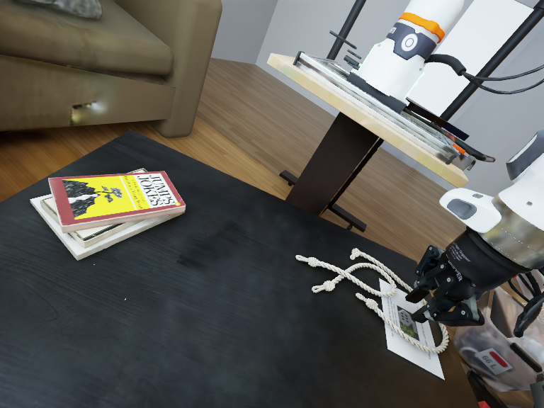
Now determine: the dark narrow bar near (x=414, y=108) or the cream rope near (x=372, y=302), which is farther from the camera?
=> The dark narrow bar
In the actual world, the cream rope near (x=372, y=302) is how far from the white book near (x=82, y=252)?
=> Approximately 53.4cm
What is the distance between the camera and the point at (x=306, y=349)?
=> Approximately 40.3cm
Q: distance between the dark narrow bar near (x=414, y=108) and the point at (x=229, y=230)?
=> Approximately 78.4cm
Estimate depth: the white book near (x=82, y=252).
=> Approximately 35.3cm
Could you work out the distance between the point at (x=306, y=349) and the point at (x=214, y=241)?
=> Approximately 25.0cm
